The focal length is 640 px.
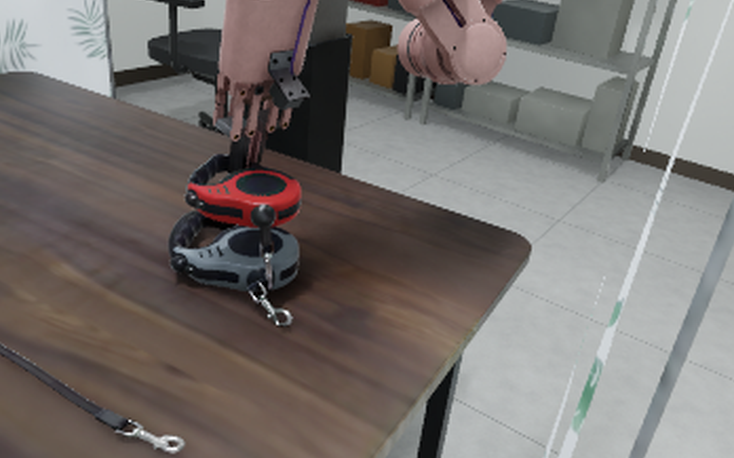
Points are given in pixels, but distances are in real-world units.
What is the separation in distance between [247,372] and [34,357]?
0.579 feet

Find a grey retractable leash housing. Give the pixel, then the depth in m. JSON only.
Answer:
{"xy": [216, 264], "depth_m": 0.648}

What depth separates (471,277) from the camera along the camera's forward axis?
0.73m

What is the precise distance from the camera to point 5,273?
0.66 m

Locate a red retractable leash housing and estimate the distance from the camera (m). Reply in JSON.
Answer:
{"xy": [262, 210], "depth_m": 0.599}

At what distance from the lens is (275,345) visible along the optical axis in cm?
59.4

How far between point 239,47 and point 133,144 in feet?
1.53

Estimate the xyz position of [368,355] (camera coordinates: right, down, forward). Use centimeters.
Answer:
(0.1, 11.6, 59.3)

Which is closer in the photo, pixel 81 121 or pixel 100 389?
pixel 100 389

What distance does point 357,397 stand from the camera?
54.3 centimetres

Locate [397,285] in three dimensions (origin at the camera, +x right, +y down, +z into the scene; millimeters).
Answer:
(34, 62, 700)

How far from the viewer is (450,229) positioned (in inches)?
32.65

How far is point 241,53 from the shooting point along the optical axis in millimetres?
572

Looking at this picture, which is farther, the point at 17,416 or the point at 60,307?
the point at 60,307

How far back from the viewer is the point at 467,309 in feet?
2.21

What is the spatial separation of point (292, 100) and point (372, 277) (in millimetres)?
220

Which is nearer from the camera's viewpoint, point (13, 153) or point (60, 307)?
point (60, 307)

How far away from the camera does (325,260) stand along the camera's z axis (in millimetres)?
732

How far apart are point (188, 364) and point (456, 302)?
0.913ft
